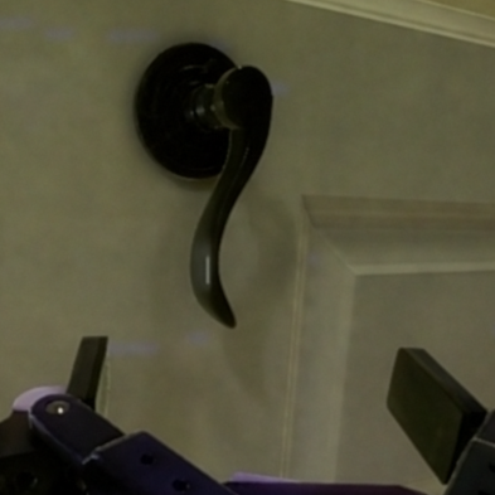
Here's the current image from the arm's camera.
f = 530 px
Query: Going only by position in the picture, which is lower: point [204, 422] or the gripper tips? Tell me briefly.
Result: In the picture, point [204, 422] appears lower than the gripper tips.
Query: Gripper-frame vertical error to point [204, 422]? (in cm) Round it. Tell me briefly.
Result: Shift 10 cm down.
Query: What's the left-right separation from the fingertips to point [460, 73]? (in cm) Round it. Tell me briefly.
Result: For point [460, 73]: 17 cm right.
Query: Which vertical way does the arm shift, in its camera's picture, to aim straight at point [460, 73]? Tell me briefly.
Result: The answer is up.
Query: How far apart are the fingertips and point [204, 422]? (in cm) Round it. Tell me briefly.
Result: roughly 15 cm
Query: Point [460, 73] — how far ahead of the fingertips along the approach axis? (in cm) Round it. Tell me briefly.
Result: Approx. 21 cm.
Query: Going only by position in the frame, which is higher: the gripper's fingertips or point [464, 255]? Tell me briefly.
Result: Point [464, 255] is higher in the frame.
